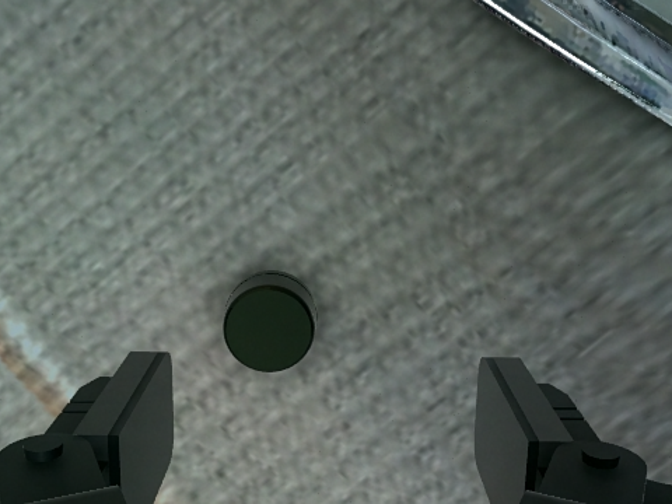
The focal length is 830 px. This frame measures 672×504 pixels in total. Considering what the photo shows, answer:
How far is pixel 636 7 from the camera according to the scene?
26.5 centimetres

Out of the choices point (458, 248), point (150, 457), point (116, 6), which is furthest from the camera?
point (458, 248)

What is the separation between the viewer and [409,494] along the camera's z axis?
305 mm

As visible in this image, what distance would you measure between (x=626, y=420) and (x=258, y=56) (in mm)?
183

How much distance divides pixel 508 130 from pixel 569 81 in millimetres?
25

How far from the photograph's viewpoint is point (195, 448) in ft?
0.979

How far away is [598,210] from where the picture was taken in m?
0.281

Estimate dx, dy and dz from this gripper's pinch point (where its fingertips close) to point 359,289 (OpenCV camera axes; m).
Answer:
(0.010, -0.016, 0.132)

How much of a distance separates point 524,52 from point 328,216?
0.084 meters

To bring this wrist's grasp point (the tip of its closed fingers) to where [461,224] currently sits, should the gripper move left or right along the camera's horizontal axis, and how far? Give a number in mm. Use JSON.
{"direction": "right", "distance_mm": 45}

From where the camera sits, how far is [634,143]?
0.905 ft

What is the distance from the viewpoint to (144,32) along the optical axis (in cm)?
26.5

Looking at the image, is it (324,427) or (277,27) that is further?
(324,427)

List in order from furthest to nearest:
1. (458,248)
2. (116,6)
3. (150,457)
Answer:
(458,248) > (116,6) > (150,457)

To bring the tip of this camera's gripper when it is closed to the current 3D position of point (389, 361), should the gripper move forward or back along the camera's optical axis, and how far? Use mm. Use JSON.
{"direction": "forward", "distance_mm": 139}

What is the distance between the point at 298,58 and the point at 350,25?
0.77 inches

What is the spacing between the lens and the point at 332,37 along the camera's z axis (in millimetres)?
266

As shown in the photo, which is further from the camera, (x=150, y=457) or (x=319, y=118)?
(x=319, y=118)

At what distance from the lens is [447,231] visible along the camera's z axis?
28.2cm

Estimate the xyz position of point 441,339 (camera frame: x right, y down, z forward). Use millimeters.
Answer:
(37, 31, 291)

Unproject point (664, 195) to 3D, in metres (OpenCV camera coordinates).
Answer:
(0.112, -0.019, 0.280)

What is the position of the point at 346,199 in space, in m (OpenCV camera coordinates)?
(0.004, -0.018, 0.278)

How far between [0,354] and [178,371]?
0.062m

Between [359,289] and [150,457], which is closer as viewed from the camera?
[150,457]

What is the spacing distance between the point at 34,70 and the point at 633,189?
0.662 ft

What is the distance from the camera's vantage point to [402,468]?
0.991 ft

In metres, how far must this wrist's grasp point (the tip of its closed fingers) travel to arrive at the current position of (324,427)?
0.148
